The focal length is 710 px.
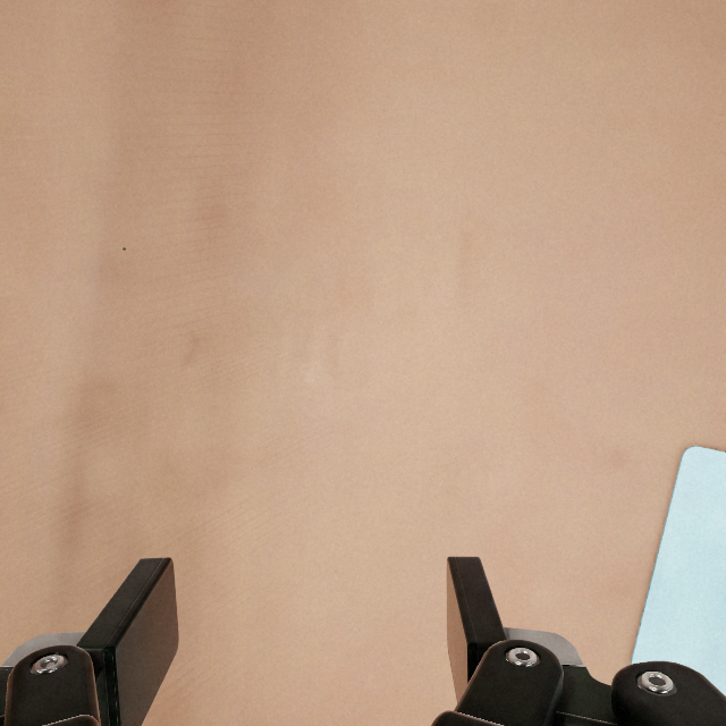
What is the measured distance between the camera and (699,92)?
0.597 m

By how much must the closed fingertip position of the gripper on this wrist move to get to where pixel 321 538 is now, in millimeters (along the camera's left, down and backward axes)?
(24, 98, -446)

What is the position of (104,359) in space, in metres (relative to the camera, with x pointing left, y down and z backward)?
(0.212, -0.003, -0.583)

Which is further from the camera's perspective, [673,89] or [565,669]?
[673,89]

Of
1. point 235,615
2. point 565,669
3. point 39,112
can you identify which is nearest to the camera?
point 565,669

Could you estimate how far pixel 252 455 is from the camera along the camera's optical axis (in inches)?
23.48

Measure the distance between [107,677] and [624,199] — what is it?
0.582 meters

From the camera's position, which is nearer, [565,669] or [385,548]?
[565,669]

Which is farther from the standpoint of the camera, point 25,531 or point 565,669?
point 25,531

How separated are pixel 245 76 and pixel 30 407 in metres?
0.322

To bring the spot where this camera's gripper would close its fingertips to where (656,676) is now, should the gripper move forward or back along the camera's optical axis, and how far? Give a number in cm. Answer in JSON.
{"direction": "back", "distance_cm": 5.7}

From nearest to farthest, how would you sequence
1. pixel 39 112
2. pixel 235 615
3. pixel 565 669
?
pixel 565 669
pixel 39 112
pixel 235 615

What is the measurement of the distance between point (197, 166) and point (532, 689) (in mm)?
542

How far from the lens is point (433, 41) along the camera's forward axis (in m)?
0.580

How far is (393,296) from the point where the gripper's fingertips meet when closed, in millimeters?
449

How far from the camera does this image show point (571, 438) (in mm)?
613

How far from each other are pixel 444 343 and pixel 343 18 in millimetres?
277

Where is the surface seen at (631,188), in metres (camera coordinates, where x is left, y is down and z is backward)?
(-0.227, -0.147, -0.600)

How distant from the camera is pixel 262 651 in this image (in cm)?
61.0

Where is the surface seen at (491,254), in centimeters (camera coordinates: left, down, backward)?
(-10.8, -9.1, -59.6)

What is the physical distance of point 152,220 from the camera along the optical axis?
0.577 m

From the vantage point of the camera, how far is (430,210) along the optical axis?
1.937 feet

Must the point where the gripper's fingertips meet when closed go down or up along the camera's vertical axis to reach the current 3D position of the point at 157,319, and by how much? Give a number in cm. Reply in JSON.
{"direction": "up", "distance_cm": 8.7}

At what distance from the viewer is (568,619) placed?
2.051 feet

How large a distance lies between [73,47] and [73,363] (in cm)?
25.2

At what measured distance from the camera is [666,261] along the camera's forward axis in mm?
607

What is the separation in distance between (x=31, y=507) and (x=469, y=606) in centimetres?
55.0
